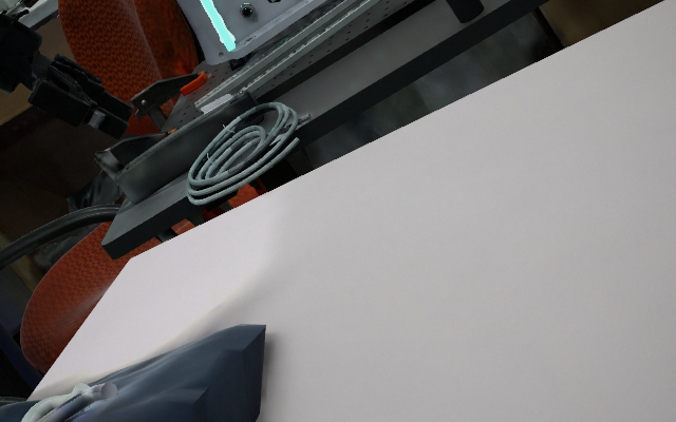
The coiled cord located at (x=202, y=159) is how far from the camera? (in m)
The depth is 1.46 m.
Between the spot at (x=397, y=137) and the spot at (x=373, y=12), what's closest to the camera?
The spot at (x=397, y=137) is closer.
Find the distance between the spot at (x=335, y=63) and the camera. (in m)
The depth is 1.54 m.
Please compute the straight-line distance between the spot at (x=373, y=12) and the coiled cord located at (x=202, y=159). (in m)
Close to 0.28 m.
Which has more distance from the camera: the spot at (x=450, y=370) or the spot at (x=148, y=83)?
The spot at (x=148, y=83), it's more distant.
